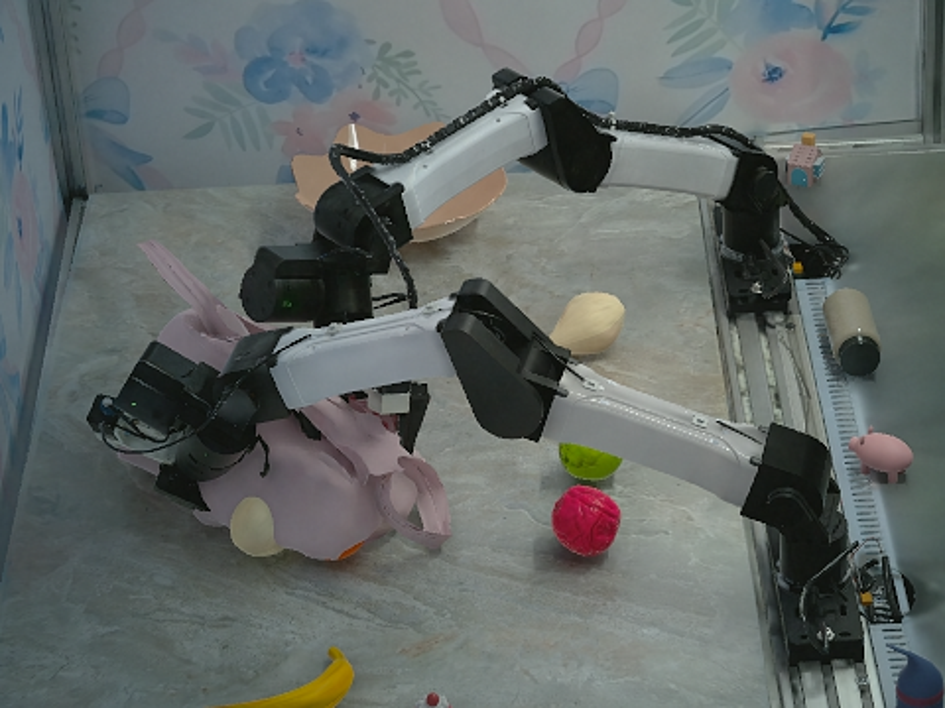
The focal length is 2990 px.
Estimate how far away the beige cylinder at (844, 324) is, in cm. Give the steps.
Physical span ≈ 5.2 cm
Endpoints: (827, 330), (873, 316)
Apparent span = √((873 - 827)² + (330 - 316)²) = 48 px
Distance = focal length × physical span / apparent span = 2990 × 5.2 / 48 = 323.9 cm
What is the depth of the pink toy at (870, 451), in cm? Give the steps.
Physical span ≈ 6.4 cm
Endpoints: (848, 443), (907, 467)
Apparent span = √((907 - 848)² + (467 - 443)²) = 64 px
Distance = focal length × physical span / apparent span = 2990 × 6.4 / 64 = 299.0 cm
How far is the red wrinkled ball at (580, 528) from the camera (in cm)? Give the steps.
Physical span ≈ 6.3 cm
Endpoints: (570, 550), (600, 490)
Apparent span = √((600 - 570)² + (550 - 490)²) = 67 px
Distance = focal length × physical span / apparent span = 2990 × 6.3 / 67 = 281.1 cm
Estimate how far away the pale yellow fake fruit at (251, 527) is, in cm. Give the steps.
Physical span ≈ 5.6 cm
Endpoints: (241, 501), (263, 556)
Apparent span = √((263 - 241)² + (556 - 501)²) = 59 px
Distance = focal length × physical span / apparent span = 2990 × 5.6 / 59 = 283.8 cm
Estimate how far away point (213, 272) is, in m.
3.324
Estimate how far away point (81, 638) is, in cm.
275.9
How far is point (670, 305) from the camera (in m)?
3.238
